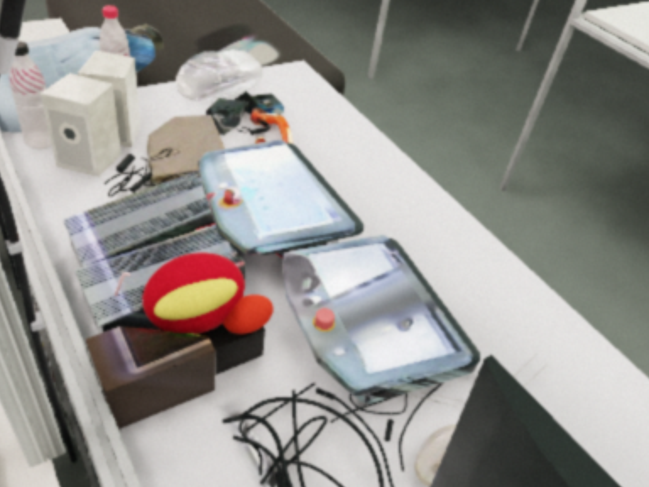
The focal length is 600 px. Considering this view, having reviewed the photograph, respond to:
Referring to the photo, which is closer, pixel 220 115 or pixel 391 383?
pixel 391 383

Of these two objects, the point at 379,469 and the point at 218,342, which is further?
the point at 218,342

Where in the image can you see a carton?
[71,102]

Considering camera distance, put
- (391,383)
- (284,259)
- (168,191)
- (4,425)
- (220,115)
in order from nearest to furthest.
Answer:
(4,425) < (391,383) < (284,259) < (168,191) < (220,115)

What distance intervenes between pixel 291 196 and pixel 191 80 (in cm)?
62.6

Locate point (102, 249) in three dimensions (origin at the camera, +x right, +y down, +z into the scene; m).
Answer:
(-0.364, 0.009, 0.996)

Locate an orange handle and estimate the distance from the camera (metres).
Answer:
[259,115], 1.427 metres

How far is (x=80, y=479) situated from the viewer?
58.04 inches

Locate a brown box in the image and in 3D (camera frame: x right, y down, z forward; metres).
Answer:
(139, 377), at (-0.243, 0.176, 0.799)

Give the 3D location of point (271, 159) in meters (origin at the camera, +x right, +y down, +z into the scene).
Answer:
(-0.103, -0.162, 1.165)

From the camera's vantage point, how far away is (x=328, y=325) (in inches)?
36.83

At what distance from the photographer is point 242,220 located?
103.3 centimetres

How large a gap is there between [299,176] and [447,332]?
0.398m

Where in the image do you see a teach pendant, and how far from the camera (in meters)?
(240, 185), 1.100 meters

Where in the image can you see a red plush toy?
(208, 301)

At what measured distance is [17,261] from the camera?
566 millimetres

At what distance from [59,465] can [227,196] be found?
90.1 cm

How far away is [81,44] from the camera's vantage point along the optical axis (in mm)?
1418

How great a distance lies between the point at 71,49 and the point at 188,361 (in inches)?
36.11

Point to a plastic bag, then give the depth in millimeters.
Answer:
[212, 76], 1563 millimeters

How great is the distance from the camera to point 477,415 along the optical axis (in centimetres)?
49.8

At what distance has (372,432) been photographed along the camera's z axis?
2.849 ft

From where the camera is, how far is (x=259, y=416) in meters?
0.855
